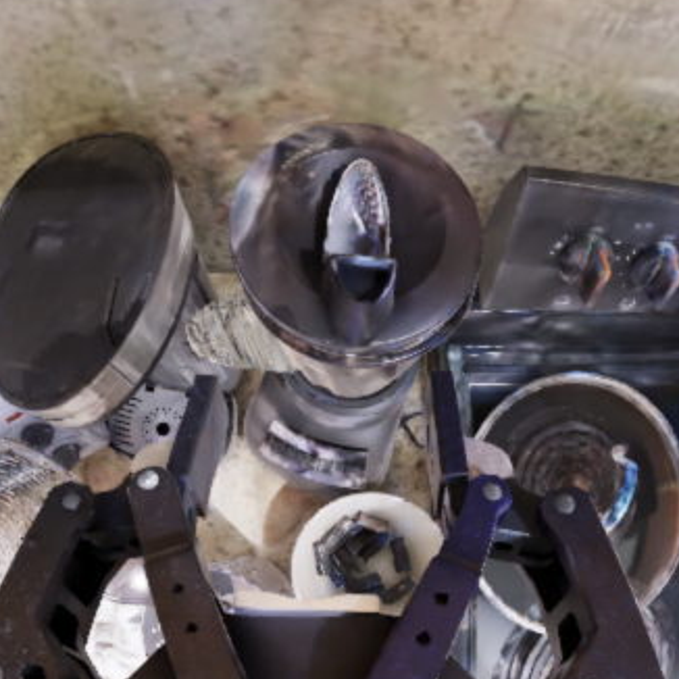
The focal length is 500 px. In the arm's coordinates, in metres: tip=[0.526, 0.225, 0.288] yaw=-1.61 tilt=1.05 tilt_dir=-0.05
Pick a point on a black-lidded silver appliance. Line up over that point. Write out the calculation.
Black-lidded silver appliance: at (67, 238)
Where the gripper would land: (329, 485)
Error right in the picture ≈ -0.183 m
Error up in the picture ≈ 0.128 m
Picture right, in the arm's axes = (cos(yaw), sin(yaw)) = (cos(-1.61), sin(-1.61)) = (-0.039, -0.999)
Picture up, in the arm's axes = (-sin(yaw), cos(yaw)) = (0.999, -0.039)
Move = error right × picture right + error up × picture up = -0.183 × (-0.039, -0.999) + 0.128 × (0.999, -0.039) = (0.135, 0.178) m
Goal = tip + move = (0.526, 0.225) + (0.135, 0.178) = (0.661, 0.403) m
Length of the move = √(0.135² + 0.178²) = 0.223 m
Lined up before the move (within 0.02 m)? 0.223 ≥ 0.02, so no
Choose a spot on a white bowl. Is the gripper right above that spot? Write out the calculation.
White bowl: at (384, 507)
Where the gripper would land: (329, 485)
Error right in the picture ≈ 0.058 m
Error up in the picture ≈ -0.024 m
Picture right, in the arm's axes = (cos(yaw), sin(yaw)) = (cos(-1.61), sin(-1.61)) = (-0.039, -0.999)
Picture up, in the arm's axes = (-sin(yaw), cos(yaw)) = (0.999, -0.039)
Move = error right × picture right + error up × picture up = 0.058 × (-0.039, -0.999) + (-0.024) × (0.999, -0.039) = (-0.026, -0.057) m
Goal = tip + move = (0.526, 0.225) + (-0.026, -0.057) = (0.500, 0.168) m
Length of the move = √((-0.026)² + (-0.057)²) = 0.063 m
Lined up (within 0.02 m)? 0.063 ≥ 0.02, so no
